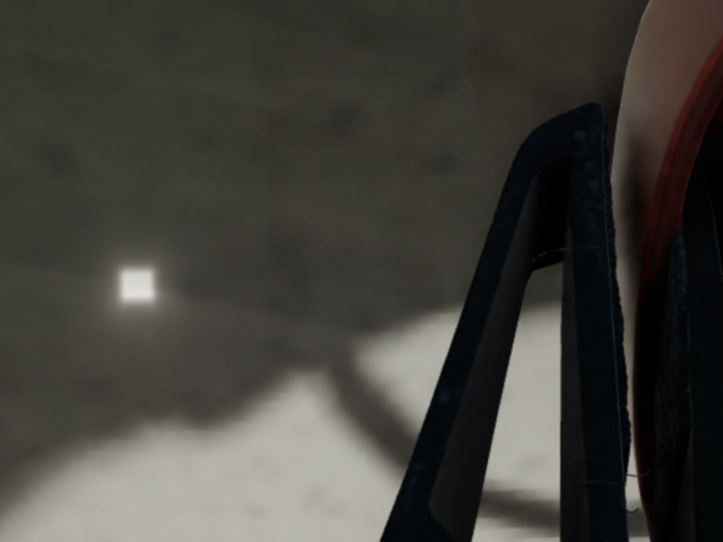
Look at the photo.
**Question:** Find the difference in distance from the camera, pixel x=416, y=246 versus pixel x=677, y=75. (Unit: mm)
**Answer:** 54

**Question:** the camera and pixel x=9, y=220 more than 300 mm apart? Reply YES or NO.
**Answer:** NO

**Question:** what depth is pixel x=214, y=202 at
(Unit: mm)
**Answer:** 150

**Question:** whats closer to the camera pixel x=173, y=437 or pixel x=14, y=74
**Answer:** pixel x=14, y=74

